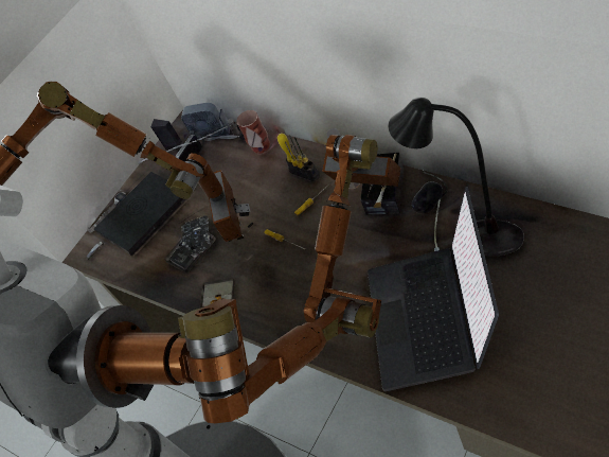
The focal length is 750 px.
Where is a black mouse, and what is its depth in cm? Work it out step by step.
Location: (424, 200)
Opposite edges: (416, 212), (438, 183)
Apparent size = √((438 − 416)² + (212 − 183)²) = 36 px
True size ≈ 9.3 cm
Depth = focal length × true size / apparent size = 750 × 9.3 / 36 = 193.8 cm
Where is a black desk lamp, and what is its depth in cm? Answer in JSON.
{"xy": [419, 115], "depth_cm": 144.6}
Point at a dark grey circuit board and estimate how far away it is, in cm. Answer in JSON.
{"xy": [201, 223], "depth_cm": 201.2}
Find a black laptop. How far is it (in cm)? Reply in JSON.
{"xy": [419, 332], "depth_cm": 163.8}
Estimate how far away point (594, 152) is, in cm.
154.5
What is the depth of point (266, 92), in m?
2.033
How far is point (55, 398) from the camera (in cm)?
127.1
